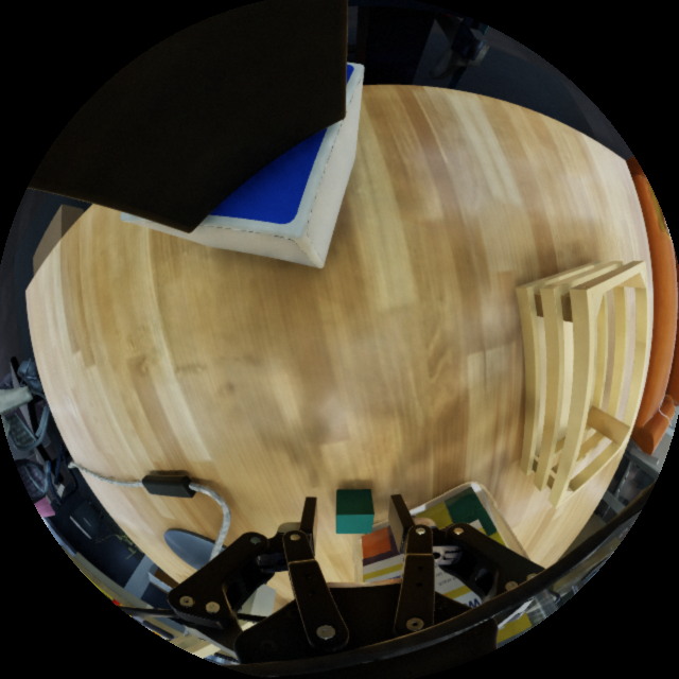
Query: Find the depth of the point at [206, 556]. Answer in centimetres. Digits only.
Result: 16.9
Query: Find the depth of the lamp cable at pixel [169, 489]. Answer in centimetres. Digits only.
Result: 14.0
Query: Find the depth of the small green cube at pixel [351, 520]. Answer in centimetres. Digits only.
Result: 12.6
